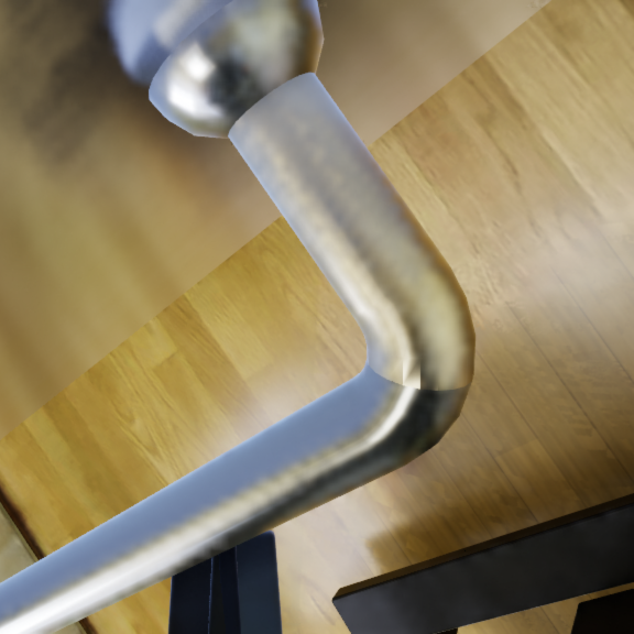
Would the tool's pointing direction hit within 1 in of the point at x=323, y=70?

no

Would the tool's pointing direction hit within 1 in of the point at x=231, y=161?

no

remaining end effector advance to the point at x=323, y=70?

0.6 in

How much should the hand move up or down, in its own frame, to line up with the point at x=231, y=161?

1.8 in up

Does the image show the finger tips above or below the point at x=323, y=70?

below

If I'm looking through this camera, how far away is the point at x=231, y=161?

3.9 in

